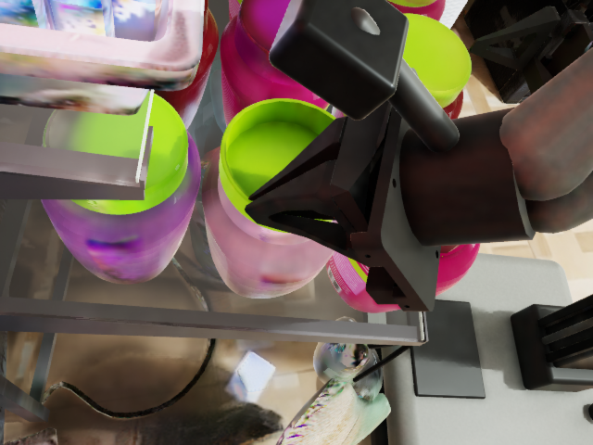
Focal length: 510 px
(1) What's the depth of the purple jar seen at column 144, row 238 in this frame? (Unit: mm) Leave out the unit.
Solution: 333
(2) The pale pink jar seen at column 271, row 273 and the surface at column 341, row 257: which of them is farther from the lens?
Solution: surface at column 341, row 257
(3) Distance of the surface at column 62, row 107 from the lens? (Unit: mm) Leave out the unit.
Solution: 232
